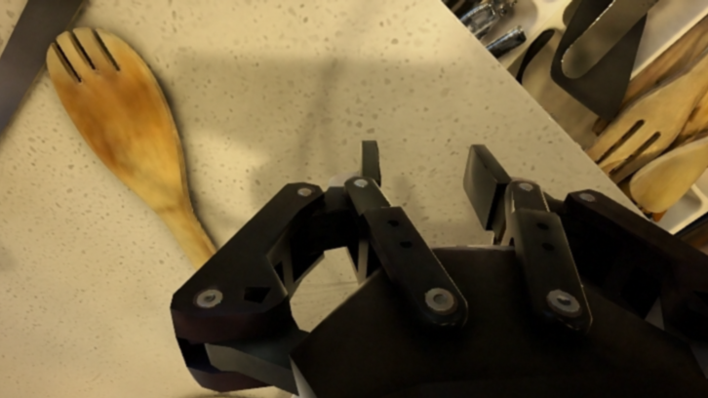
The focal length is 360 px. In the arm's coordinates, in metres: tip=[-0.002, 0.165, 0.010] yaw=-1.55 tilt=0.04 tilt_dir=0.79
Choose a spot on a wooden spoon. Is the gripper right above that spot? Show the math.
Wooden spoon: at (676, 166)
Spot straight below the gripper: (407, 118)
Offset right in the image ~ 0.254 m
Offset up in the image ~ -0.059 m
Image right, in the arm's axes = (cos(yaw), sin(yaw)) = (cos(-1.55), sin(-1.55)) = (0.021, -1.000)
Image up, in the arm's axes = (-sin(yaw), cos(yaw)) = (1.000, 0.021)
Move = offset right * image right + offset up * image up = 0.254 * (0.021, -1.000) + (-0.059) * (1.000, 0.021) = (-0.054, -0.255) m
New position = tip + move = (-0.002, 0.165) + (-0.054, -0.255) = (-0.056, -0.090) m
Length of the move = sqrt((-0.054)**2 + (-0.255)**2) = 0.261 m
Lined up (within 0.02 m)? 0.261 >= 0.02, so no
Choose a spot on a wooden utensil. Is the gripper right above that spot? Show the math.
Wooden utensil: at (144, 147)
Spot straight below the gripper: (407, 118)
Offset right in the image ~ -0.160 m
Offset up in the image ~ -0.022 m
Image right, in the arm's axes = (cos(yaw), sin(yaw)) = (cos(-1.55), sin(-1.55)) = (0.021, -1.000)
Image up, in the arm's axes = (-sin(yaw), cos(yaw)) = (1.000, 0.021)
Move = offset right * image right + offset up * image up = -0.160 * (0.021, -1.000) + (-0.022) * (1.000, 0.021) = (-0.025, 0.160) m
New position = tip + move = (-0.002, 0.165) + (-0.025, 0.160) = (-0.027, 0.325) m
Length of the move = sqrt((-0.025)**2 + 0.160**2) = 0.162 m
Lined up (within 0.02 m)? 0.162 >= 0.02, so no
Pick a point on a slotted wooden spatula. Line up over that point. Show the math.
Slotted wooden spatula: at (659, 103)
Spot straight below the gripper: (407, 118)
Offset right in the image ~ 0.223 m
Offset up in the image ~ -0.008 m (as if seen from straight overhead; perspective puts the point's pixel above the landing spot)
Image right, in the arm's axes = (cos(yaw), sin(yaw)) = (cos(-1.55), sin(-1.55)) = (0.021, -1.000)
Image up, in the arm's axes = (-sin(yaw), cos(yaw)) = (1.000, 0.021)
Move = offset right * image right + offset up * image up = 0.223 * (0.021, -1.000) + (-0.008) * (1.000, 0.021) = (-0.003, -0.223) m
New position = tip + move = (-0.002, 0.165) + (-0.003, -0.223) = (-0.005, -0.058) m
Length of the move = sqrt((-0.003)**2 + (-0.223)**2) = 0.223 m
Lined up already (within 0.02 m)? 0.223 >= 0.02, so no
